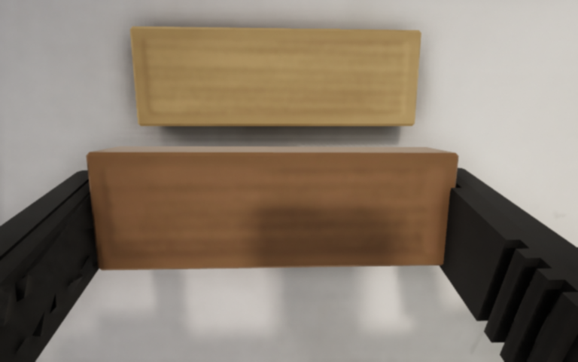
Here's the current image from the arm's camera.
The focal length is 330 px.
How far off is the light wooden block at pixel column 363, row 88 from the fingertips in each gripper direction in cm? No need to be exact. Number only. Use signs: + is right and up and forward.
2, 2, 2
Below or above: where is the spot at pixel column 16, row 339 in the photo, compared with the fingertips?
below
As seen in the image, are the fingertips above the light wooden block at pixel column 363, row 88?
no
